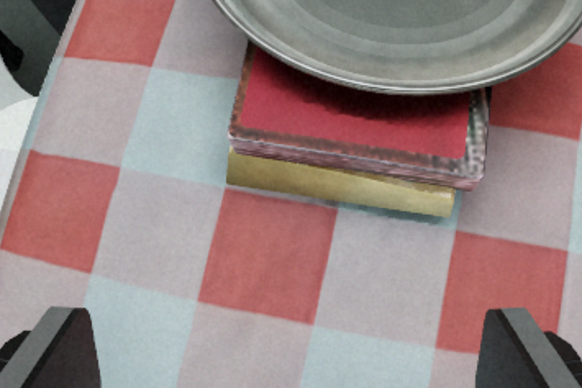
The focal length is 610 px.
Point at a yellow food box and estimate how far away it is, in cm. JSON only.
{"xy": [394, 192], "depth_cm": 18.9}
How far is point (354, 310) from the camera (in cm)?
19.8
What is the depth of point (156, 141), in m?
0.219
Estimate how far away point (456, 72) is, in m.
0.175
